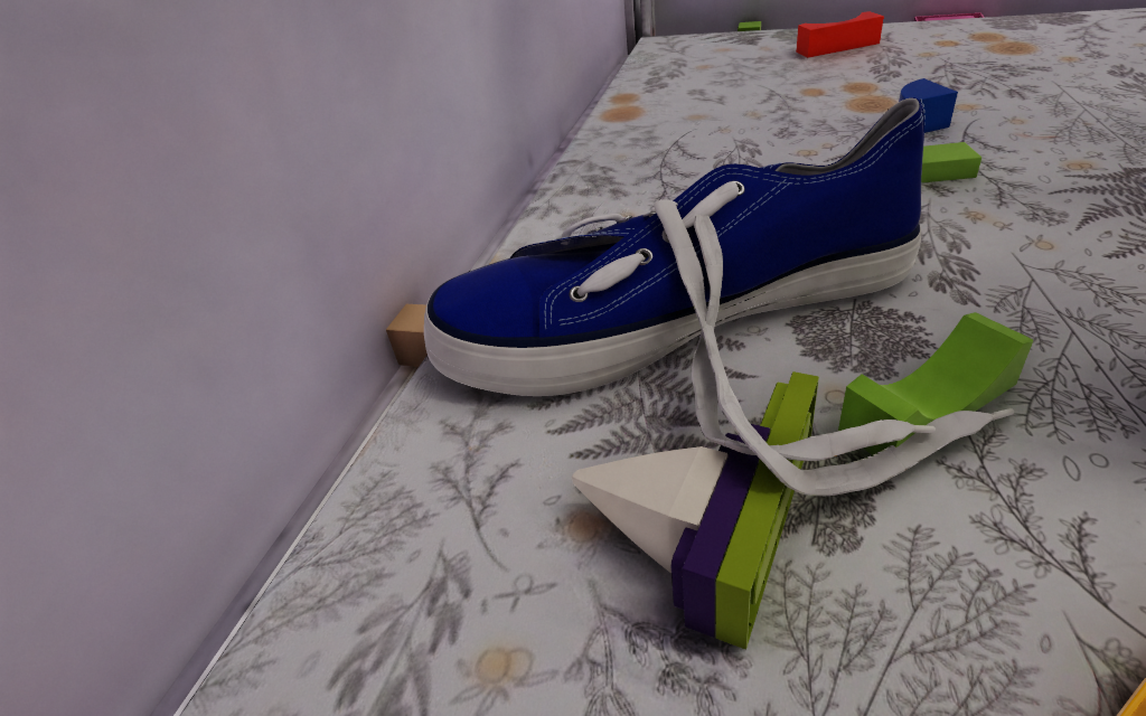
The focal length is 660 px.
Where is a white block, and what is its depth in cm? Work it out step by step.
Position in the image: (687, 489)
Opposite edges: (618, 528), (684, 448)
Size in the image = √((684 - 618)² + (528 - 448)²) = 104 px
Actual size ≈ 3.6 cm
Depth = focal length × actual size / size in the image = 660 × 3.6 / 104 = 22.8 cm
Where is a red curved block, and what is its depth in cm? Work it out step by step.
Position in the image: (864, 29)
Opposite edges: (797, 42), (882, 26)
Size in the image = √((882 - 797)² + (42 - 26)²) = 86 px
Actual size ≈ 8.0 cm
Depth = focal length × actual size / size in the image = 660 × 8.0 / 86 = 61.4 cm
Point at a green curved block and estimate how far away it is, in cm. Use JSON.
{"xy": [967, 366], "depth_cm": 26.7}
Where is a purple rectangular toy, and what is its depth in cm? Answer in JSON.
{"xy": [698, 602], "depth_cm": 19.7}
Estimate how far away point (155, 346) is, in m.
0.219
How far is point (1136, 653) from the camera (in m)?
0.188
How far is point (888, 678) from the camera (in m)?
0.191
